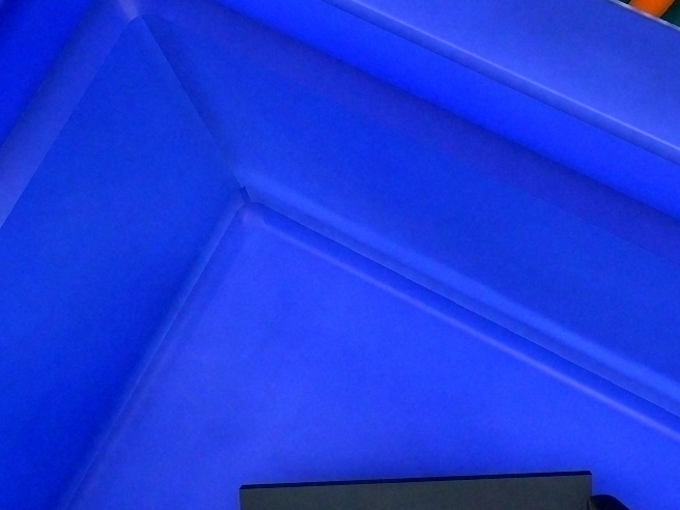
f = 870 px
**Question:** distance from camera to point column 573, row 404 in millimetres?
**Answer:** About 135 mm.

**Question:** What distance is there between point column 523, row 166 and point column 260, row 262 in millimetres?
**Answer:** About 63 mm.

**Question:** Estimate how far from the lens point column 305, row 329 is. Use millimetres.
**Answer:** About 143 mm.

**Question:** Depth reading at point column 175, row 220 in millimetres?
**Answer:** About 134 mm.

